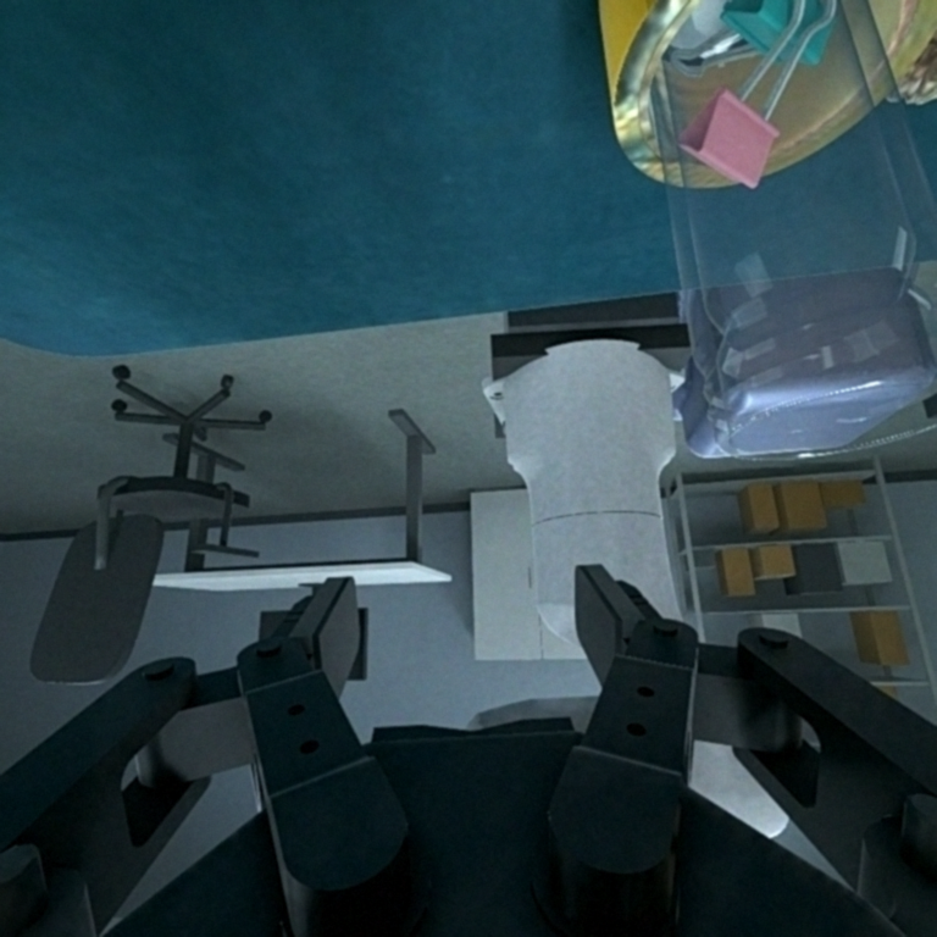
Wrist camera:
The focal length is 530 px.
- Are the gripper fingertips closer than 10 cm to point x=350, y=50? Return a boolean.
- false
- From the wrist camera's point of view, how high or low is point x=532, y=387 relative to the gripper's aim? Roughly is fine.
- up: 5 cm
- Is the target, point x=532, y=387, left or right of where the fingers are?
- right
- To center the gripper on point x=559, y=86, go left or right?
- right
- In the direction the fingers point, how far is point x=559, y=86 ahead of the jaws? Roughly is fine.
- 13 cm
- Tell me whether the jaws would still fall short of point x=532, y=387 once pushed 50 cm along their axis. Return a boolean.
- false
